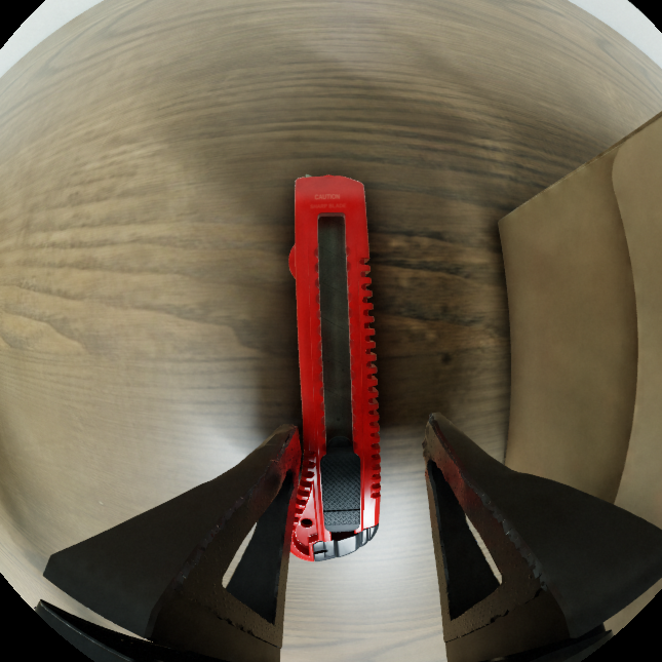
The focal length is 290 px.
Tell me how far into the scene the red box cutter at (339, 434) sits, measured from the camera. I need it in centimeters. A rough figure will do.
around 9 cm
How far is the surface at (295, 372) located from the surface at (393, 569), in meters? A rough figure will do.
around 0.11 m
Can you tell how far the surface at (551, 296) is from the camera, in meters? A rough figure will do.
around 0.07 m
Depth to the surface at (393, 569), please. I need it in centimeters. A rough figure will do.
around 11 cm
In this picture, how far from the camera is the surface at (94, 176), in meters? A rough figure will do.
around 0.10 m
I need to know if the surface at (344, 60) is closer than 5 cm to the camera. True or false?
false
